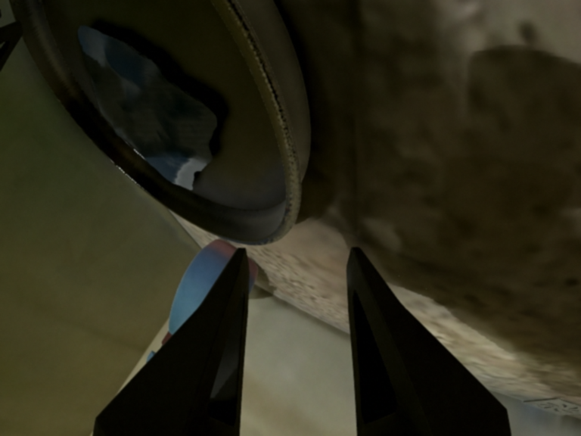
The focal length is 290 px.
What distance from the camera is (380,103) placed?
0.087 m

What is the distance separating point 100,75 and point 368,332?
220 mm

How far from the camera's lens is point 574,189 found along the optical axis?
6.1 cm

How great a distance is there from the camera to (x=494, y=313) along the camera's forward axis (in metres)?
0.144

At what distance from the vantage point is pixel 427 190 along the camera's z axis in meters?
0.105

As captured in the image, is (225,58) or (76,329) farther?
(76,329)

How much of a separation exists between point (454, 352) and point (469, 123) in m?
0.254

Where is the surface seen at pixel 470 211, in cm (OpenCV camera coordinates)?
(7.0, -0.2, 9.9)

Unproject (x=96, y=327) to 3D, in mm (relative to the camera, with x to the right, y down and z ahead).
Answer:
(-283, 160, 341)

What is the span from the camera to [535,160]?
0.066m

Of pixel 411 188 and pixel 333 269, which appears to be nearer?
pixel 411 188

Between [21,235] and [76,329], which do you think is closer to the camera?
[21,235]

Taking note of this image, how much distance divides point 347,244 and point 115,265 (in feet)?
1.071

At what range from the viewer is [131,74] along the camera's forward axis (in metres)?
0.129

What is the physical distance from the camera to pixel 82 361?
327 millimetres

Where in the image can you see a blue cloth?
(133, 98)

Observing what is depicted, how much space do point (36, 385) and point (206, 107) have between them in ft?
1.482

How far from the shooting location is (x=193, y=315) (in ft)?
0.227
